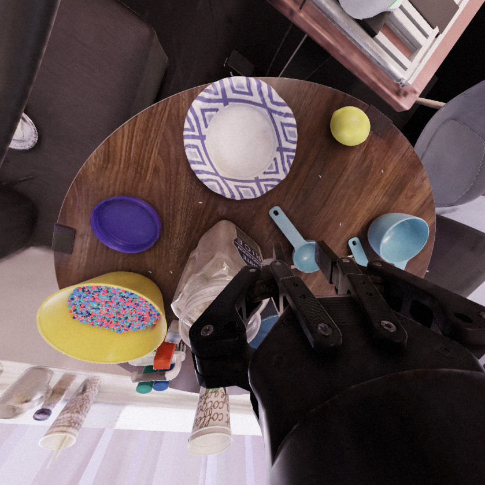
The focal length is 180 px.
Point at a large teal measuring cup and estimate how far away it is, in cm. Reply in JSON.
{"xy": [411, 230], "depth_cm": 33.9}
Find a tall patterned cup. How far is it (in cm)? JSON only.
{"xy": [76, 405], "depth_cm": 58.2}
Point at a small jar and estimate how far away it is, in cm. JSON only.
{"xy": [58, 395], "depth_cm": 59.1}
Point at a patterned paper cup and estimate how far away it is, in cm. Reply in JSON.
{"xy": [212, 435], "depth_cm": 38.8}
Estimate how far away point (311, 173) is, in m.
0.299
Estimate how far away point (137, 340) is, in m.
0.331
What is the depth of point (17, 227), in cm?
80.0
